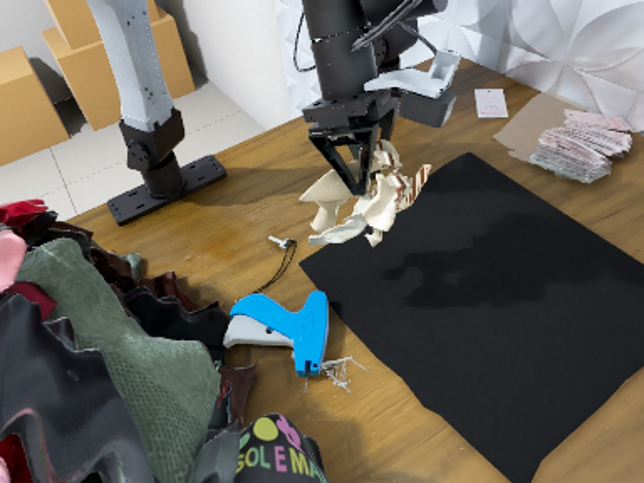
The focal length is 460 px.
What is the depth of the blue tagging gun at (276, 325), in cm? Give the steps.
Physical size ≈ 12.4 cm
Edges: (229, 315), (326, 337)
Size in pixels = √((326 − 229)² + (337 − 315)²) = 99 px
Depth = focal length × physical size / size in pixels = 460 × 12.4 / 99 = 57.6 cm
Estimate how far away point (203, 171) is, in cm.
80.0
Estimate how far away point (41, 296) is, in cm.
36.0
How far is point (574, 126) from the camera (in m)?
0.737
